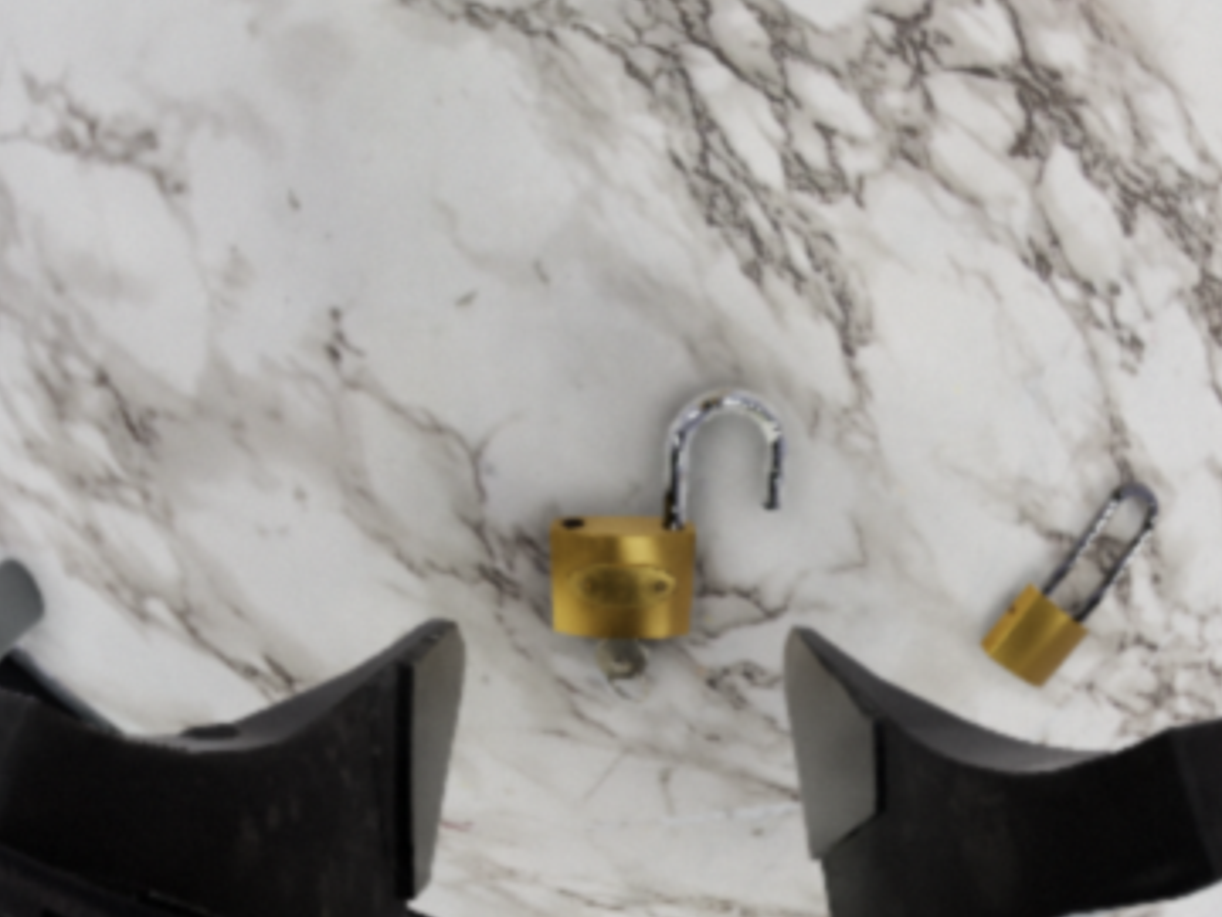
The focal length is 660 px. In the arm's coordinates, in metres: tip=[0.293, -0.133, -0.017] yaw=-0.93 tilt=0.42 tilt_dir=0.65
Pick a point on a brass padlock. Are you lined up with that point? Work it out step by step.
Brass padlock: at (643, 568)
Where the gripper would land: (622, 566)
Error right in the picture ≈ 0.006 m
Error up in the picture ≈ -0.001 m
Picture right, in the arm's axes = (cos(yaw), sin(yaw)) = (cos(-0.93), sin(-0.93)) = (0.598, -0.802)
Picture up, in the arm's axes = (-sin(yaw), cos(yaw)) = (0.802, 0.598)
Move = error right * picture right + error up * picture up = 0.006 * (0.598, -0.802) + (-0.001) * (0.802, 0.598) = (0.003, -0.005) m
New position = tip + move = (0.293, -0.133) + (0.003, -0.005) = (0.296, -0.138) m
Length of the move = sqrt(0.003^2 + (-0.005)^2) = 0.006 m
Lined up (within 0.02 m)? 0.006 < 0.02, so yes
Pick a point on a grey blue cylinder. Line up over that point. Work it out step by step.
Grey blue cylinder: at (11, 589)
Where the gripper would land: (622, 566)
Error right in the picture ≈ -0.243 m
Error up in the picture ≈ -0.015 m
Picture right, in the arm's axes = (cos(yaw), sin(yaw)) = (cos(-0.93), sin(-0.93)) = (0.598, -0.802)
Picture up, in the arm's axes = (-sin(yaw), cos(yaw)) = (0.802, 0.598)
Move = error right * picture right + error up * picture up = -0.243 * (0.598, -0.802) + (-0.015) * (0.802, 0.598) = (-0.157, 0.186) m
New position = tip + move = (0.293, -0.133) + (-0.157, 0.186) = (0.136, 0.053) m
Length of the move = sqrt((-0.157)^2 + 0.186^2) = 0.243 m
Lined up before moving (within 0.02 m)? 0.243 >= 0.02, so no
